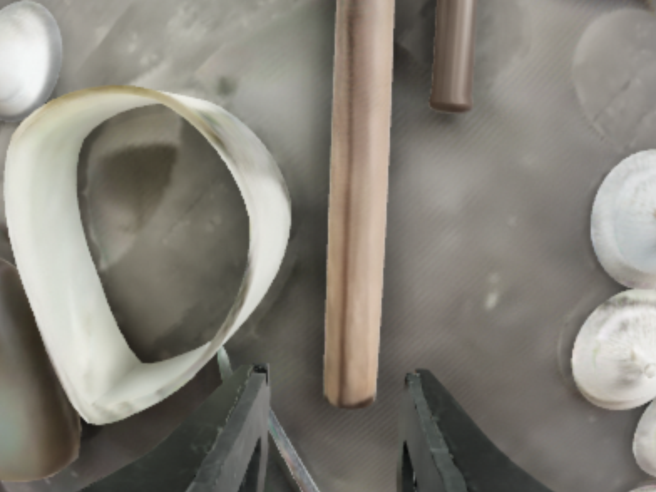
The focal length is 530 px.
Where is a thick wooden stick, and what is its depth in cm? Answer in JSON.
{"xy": [355, 102], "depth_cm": 9.5}
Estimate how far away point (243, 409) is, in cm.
7.6
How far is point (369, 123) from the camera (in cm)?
9.5
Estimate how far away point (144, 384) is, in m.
0.102
